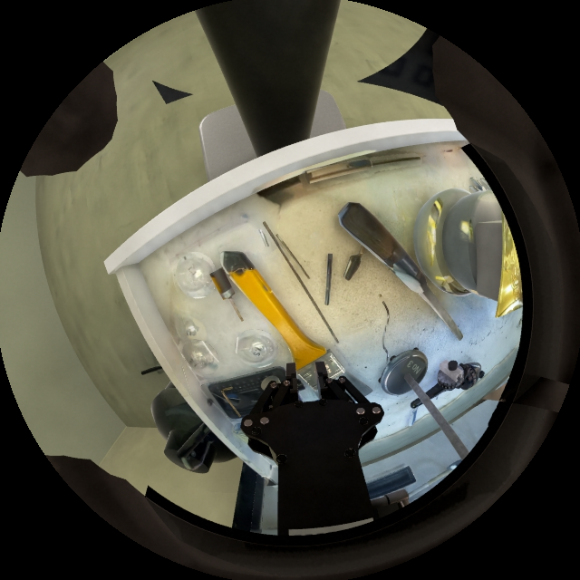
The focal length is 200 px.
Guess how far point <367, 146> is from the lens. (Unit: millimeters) around 145 mm
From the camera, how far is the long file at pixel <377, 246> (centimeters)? around 17 cm
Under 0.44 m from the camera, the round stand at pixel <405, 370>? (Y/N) Y
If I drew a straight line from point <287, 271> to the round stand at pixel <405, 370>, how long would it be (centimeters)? around 19 cm
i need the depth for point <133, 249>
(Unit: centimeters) around 15 cm
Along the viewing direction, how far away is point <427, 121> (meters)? around 0.12 m
